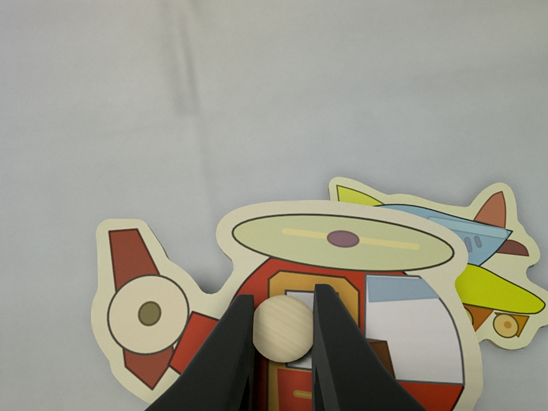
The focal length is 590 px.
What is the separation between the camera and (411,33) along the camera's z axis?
0.682 ft

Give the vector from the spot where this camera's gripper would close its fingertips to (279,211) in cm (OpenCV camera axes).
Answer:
(-0.1, -2.0, 1.2)

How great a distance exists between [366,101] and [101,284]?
4.52 inches

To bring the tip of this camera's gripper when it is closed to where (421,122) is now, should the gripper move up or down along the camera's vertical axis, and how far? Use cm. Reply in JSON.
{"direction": "up", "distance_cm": 4.8}

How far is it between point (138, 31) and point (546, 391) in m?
0.177

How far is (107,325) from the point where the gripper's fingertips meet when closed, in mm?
37

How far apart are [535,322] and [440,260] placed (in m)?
0.070

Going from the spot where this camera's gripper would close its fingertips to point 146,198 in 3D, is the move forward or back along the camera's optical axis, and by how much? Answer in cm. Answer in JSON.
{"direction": "forward", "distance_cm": 7.7}

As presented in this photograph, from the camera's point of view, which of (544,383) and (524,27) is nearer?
(544,383)

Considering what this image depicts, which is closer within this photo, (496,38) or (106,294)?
(106,294)

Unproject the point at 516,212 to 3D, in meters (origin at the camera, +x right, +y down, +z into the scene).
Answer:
(0.076, 0.002, 0.184)

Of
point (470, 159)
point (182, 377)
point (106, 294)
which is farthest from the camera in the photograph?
point (470, 159)

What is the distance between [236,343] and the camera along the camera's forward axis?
90 mm

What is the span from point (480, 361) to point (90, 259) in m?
0.121

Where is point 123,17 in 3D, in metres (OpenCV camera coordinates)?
(-0.054, -0.068, 0.213)

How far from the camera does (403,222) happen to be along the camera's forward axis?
0.410ft

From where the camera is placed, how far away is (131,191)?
19.3 cm

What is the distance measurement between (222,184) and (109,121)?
0.045 m

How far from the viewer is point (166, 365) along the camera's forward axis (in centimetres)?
11.8

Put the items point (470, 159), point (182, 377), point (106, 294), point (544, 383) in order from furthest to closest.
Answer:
point (470, 159)
point (544, 383)
point (106, 294)
point (182, 377)

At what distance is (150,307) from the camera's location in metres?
0.121

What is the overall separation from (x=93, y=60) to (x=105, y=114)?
2.2 cm

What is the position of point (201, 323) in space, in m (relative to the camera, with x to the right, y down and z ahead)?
(-0.015, 0.024, 0.120)

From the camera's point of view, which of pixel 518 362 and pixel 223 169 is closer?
pixel 518 362

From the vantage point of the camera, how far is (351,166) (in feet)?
0.635

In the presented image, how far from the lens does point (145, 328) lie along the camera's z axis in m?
0.120

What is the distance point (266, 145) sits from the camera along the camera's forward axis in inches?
7.73
